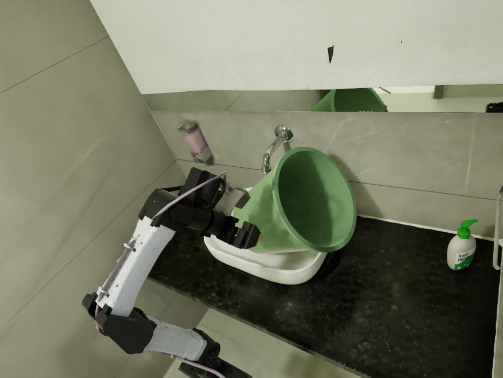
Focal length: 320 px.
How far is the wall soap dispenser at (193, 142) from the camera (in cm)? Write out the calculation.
Real size: about 8.0 cm
Edge pixels: (187, 145), (204, 137)
Apparent size = sqrt((204 - 187)^2 + (145 - 137)^2) = 19 px
Depth = focal length * real size / apparent size = 320 * 8.0 / 19 = 134.7 cm
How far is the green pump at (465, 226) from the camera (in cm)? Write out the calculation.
Real size: about 5.5 cm
Edge pixels: (460, 238), (470, 219)
Apparent size = sqrt((470 - 460)^2 + (238 - 219)^2) = 21 px
Depth = focal length * real size / apparent size = 320 * 5.5 / 21 = 83.8 cm
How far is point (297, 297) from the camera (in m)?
1.022
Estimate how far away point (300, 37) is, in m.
0.849
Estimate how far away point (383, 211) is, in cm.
112.7
